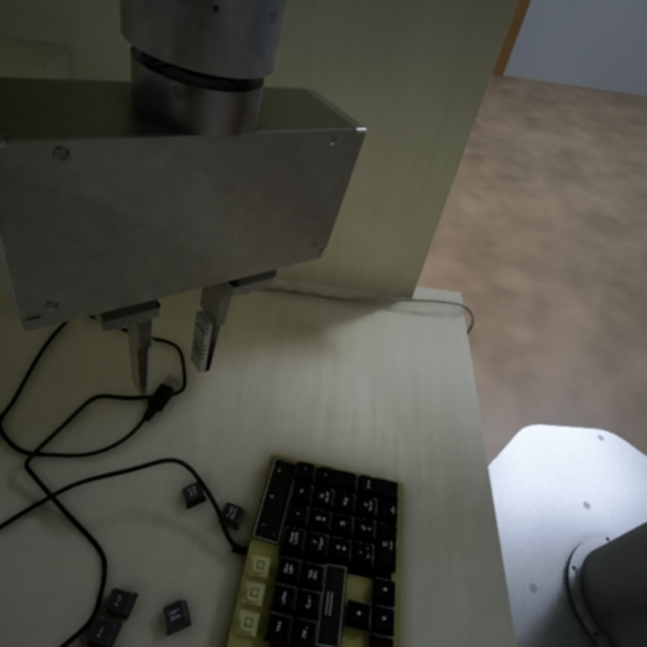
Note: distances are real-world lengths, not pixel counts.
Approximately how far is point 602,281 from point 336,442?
180.1 centimetres

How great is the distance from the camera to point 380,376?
0.51 metres

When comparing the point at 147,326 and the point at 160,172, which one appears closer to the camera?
the point at 160,172

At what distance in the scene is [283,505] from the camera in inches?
15.30

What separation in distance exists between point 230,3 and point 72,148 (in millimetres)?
62

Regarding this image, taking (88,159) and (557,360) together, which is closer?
(88,159)

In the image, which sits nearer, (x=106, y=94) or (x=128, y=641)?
(x=106, y=94)

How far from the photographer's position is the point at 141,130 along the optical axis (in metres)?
0.15

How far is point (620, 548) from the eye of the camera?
2.192 feet

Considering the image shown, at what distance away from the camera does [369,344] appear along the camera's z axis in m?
0.54

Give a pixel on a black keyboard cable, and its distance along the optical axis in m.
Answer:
(130, 469), 0.367 m

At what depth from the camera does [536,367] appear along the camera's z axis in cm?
152.4

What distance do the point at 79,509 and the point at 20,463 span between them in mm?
72

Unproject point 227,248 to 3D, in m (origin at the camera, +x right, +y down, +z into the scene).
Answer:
(-0.042, -0.033, 0.206)

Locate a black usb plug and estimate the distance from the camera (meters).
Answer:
(167, 385), 0.463 meters

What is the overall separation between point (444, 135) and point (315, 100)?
25.9 cm

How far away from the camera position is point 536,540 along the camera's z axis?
0.78m

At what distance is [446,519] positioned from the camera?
1.361ft

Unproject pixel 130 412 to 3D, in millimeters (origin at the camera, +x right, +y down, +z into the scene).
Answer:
(-186, 87, 450)
